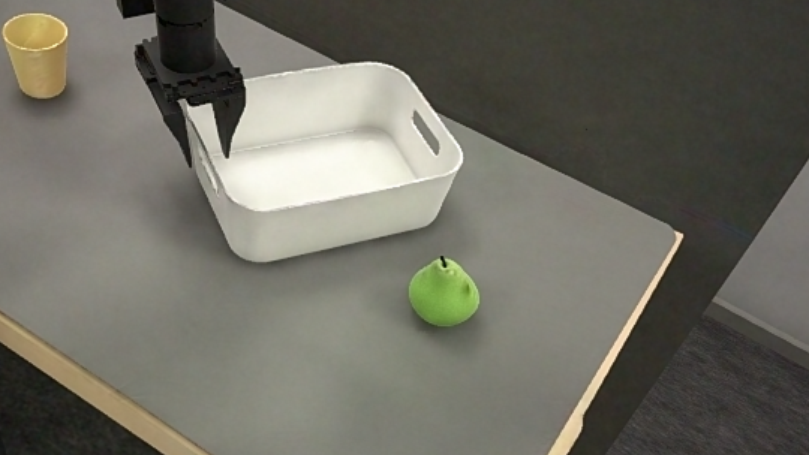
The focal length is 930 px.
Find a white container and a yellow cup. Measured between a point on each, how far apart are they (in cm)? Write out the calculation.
White container: at (345, 118), depth ~ 117.0 cm
Yellow cup: at (45, 59), depth ~ 110.4 cm
Offset in the image plane ~ 36.2 cm
Depth offset = 117.0 - 110.4 = 6.6 cm
Straight-line distance = sqrt(offset in the image plane**2 + depth offset**2) = sqrt(36.2**2 + 6.6**2) = 36.8 cm
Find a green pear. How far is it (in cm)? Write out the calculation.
Position in the image: (436, 291)
Edges: (419, 270), (467, 318)
Apparent size = sqrt((467 - 419)**2 + (318 - 270)**2) = 68 px
Actual size ~ 7.1 cm
Depth = focal length * actual size / apparent size = 930 * 7.1 / 68 = 97.1 cm
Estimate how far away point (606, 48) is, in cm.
126.1
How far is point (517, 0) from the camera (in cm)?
128.7
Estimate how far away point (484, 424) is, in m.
0.936
